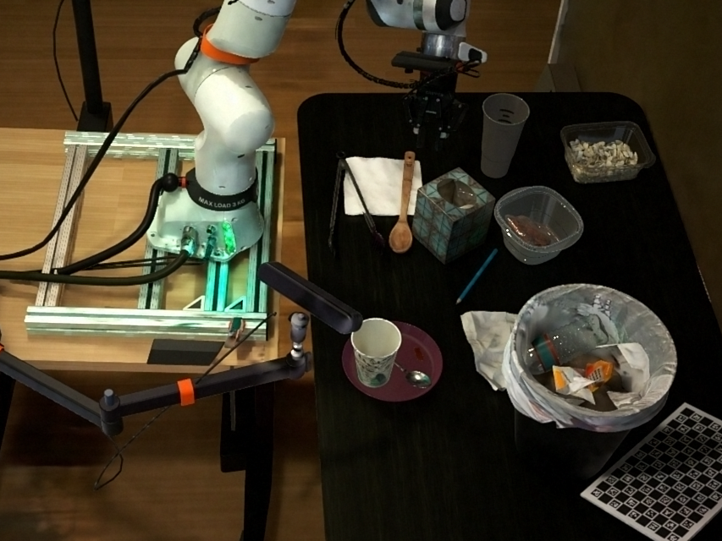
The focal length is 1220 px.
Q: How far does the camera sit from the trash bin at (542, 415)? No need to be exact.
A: Approximately 193 cm.
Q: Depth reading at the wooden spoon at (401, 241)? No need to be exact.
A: Approximately 249 cm.
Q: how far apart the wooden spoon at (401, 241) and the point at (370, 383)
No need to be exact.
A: Approximately 38 cm.
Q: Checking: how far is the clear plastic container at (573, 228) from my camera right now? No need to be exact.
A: Approximately 247 cm.
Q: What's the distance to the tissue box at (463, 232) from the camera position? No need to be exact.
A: Approximately 242 cm.
